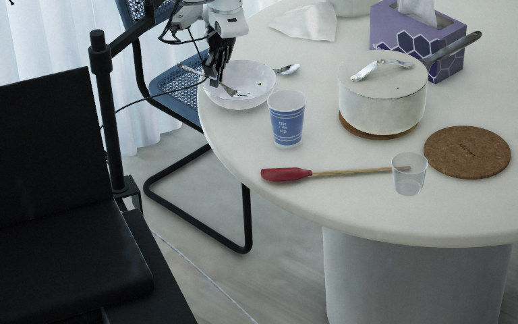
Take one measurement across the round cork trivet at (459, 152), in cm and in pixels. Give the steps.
Actual size ≈ 19.0 cm
Opposite edges: (423, 152), (510, 152)
Size in the image = 510 - 423 = 87 px
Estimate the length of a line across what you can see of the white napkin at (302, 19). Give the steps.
Actual size ≈ 16.7 cm
Opposite edges: (275, 18), (336, 21)
Size in the image = √((336 - 275)² + (21 - 18)²) = 61 px
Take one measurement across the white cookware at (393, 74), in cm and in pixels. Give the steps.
Actual size ≈ 20.2 cm
Opposite edges: (338, 74), (428, 74)
Size in the image = 428 - 338 = 90 px
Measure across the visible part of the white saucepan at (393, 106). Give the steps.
Actual size ≈ 19.2 cm
Opposite edges: (339, 107), (424, 106)
Size in the image = √((424 - 339)² + (107 - 106)²) = 85 px
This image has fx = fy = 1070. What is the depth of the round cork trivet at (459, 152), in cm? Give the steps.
Distance from the camera = focal length · actual size / size in the image = 1070 · 19.0 / 87 = 233.7 cm
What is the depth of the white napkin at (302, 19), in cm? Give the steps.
Distance from the camera = focal length · actual size / size in the image = 1070 · 16.7 / 61 = 292.9 cm
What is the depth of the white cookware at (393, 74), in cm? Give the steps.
Distance from the camera = focal length · actual size / size in the image = 1070 · 20.2 / 90 = 240.2 cm
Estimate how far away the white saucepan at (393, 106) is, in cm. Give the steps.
Distance from the camera = focal length · actual size / size in the image = 1070 · 19.2 / 85 = 241.7 cm
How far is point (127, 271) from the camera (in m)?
1.904
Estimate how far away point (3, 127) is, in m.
1.946
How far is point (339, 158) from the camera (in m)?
2.379
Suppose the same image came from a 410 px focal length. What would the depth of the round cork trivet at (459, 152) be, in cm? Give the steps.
Distance from the camera = focal length · actual size / size in the image = 410 · 19.0 / 87 = 89.5 cm
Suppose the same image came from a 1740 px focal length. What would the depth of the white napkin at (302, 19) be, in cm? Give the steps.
Distance from the camera = focal length · actual size / size in the image = 1740 · 16.7 / 61 = 476.4 cm
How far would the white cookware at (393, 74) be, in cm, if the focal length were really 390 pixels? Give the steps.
Distance from the camera = focal length · actual size / size in the image = 390 · 20.2 / 90 = 87.5 cm
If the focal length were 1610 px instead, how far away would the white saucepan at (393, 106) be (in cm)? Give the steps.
Distance from the camera = focal length · actual size / size in the image = 1610 · 19.2 / 85 = 363.7 cm
